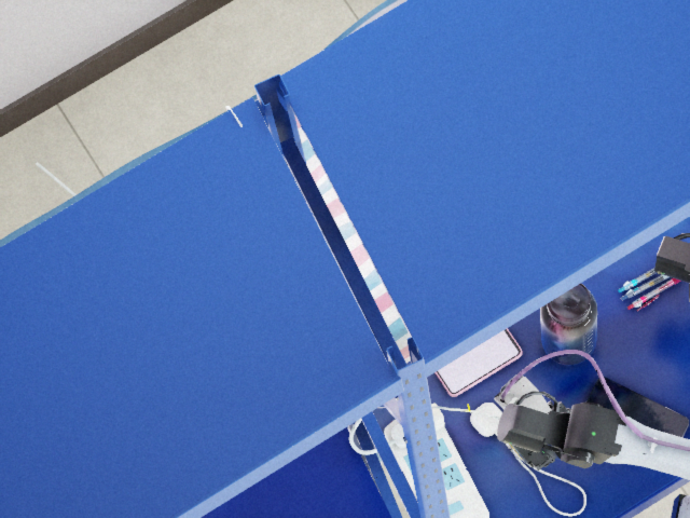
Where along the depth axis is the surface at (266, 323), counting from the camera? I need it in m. Around 3.24 m.
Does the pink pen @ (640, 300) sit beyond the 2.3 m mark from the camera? Yes.
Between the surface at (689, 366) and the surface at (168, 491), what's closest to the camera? The surface at (168, 491).
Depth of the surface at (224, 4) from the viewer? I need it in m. Around 5.59 m.
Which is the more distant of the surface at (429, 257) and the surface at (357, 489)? The surface at (357, 489).
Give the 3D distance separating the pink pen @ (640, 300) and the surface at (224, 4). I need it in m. Around 1.40 m.
